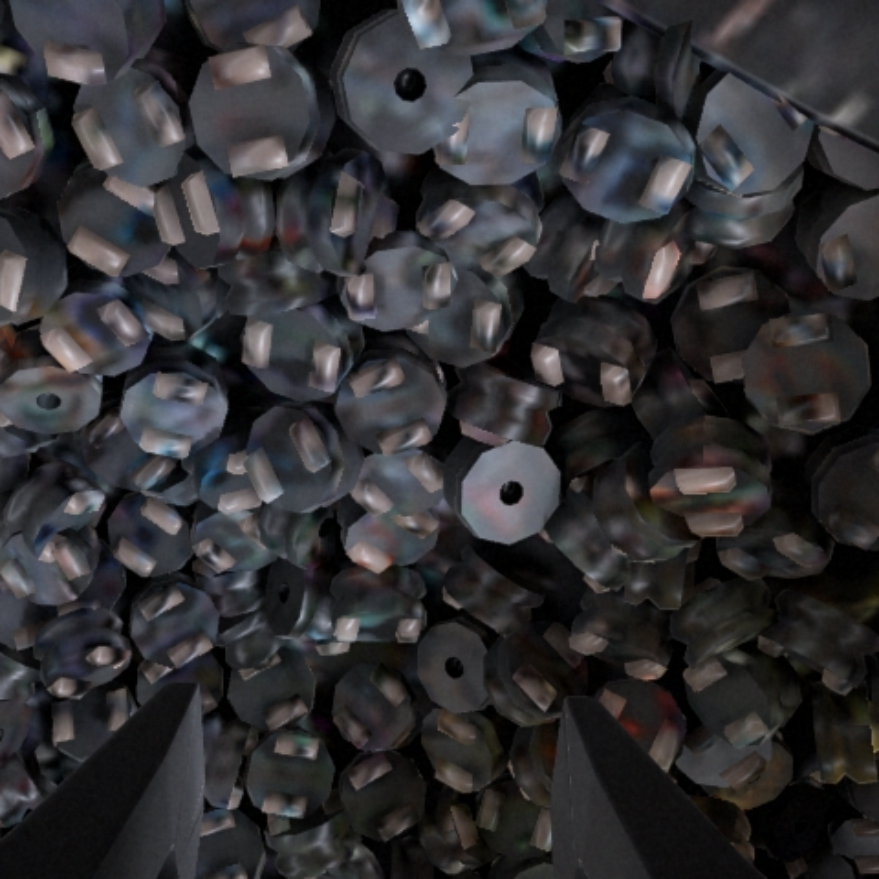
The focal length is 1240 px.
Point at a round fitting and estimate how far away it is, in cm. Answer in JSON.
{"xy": [74, 548], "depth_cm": 27.0}
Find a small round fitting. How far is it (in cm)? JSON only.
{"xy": [390, 414], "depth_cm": 22.7}
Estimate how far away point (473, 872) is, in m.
0.291
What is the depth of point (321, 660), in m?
0.293
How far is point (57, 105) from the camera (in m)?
0.211
